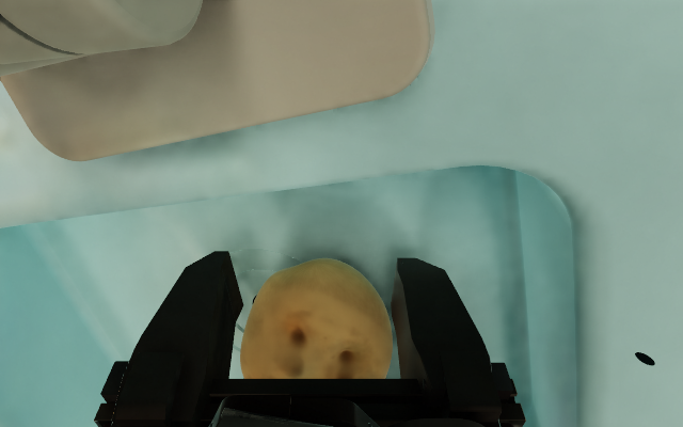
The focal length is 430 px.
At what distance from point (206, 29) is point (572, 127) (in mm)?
61

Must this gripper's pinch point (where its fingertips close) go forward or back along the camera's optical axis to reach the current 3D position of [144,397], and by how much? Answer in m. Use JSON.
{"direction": "back", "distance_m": 0.045}

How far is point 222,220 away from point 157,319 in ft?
0.207

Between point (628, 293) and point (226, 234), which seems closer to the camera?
point (628, 293)

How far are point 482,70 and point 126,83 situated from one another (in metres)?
0.060

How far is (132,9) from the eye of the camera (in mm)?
40

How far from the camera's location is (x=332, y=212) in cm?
15.7

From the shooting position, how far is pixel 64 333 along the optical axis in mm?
199

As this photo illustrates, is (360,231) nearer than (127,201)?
No

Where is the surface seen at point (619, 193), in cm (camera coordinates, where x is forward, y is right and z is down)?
(7.6, 4.9, -0.3)

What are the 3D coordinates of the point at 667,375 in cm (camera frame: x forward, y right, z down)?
(9.3, 7.0, 3.5)

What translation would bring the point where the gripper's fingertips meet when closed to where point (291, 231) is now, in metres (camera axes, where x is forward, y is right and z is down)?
(0.025, -0.010, -0.013)

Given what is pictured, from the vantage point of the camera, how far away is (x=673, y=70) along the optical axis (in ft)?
0.215

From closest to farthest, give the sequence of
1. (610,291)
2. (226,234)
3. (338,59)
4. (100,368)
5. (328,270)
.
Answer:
(338,59) < (610,291) < (328,270) < (226,234) < (100,368)

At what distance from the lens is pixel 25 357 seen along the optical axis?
182 mm

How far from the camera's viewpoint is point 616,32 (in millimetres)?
65

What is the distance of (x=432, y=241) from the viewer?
0.509ft

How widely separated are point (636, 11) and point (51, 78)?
3.75 inches

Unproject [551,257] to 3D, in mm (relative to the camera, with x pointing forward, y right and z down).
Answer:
(108, 52, 11)

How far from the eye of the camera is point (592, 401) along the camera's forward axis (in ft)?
0.333

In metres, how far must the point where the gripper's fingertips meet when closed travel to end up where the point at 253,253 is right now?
0.045

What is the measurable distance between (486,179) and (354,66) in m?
0.088

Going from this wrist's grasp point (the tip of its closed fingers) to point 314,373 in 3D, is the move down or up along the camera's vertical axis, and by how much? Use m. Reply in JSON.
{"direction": "down", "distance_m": 0.033}

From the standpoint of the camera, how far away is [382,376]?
153 mm

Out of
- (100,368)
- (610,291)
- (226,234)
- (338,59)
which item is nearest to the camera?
(338,59)

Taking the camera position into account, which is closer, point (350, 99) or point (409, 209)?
point (350, 99)

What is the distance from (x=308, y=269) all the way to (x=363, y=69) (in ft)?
0.287
